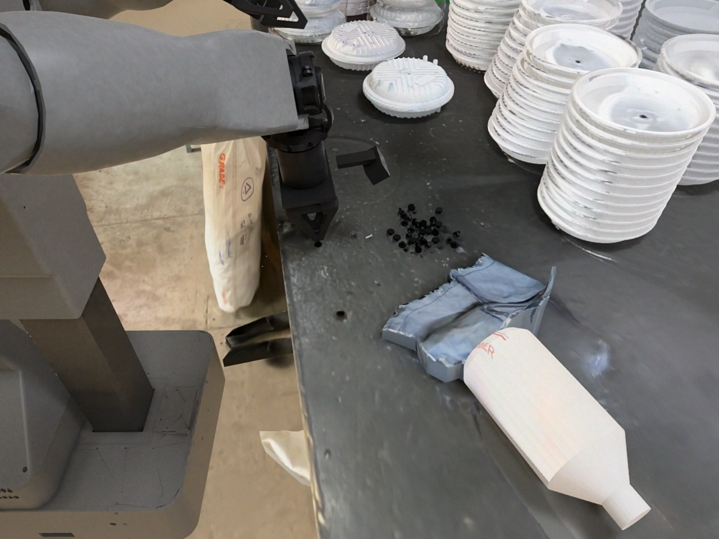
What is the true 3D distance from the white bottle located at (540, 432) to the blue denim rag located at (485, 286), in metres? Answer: 0.242m.
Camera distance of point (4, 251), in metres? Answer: 0.869m.
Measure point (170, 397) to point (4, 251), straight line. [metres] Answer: 0.646m.
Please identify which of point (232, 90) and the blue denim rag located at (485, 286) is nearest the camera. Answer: Point (232, 90).
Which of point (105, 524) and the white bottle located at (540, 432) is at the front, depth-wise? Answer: The white bottle located at (540, 432).
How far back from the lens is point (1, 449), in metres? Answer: 1.153m.
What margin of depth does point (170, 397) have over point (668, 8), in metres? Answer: 0.428m.
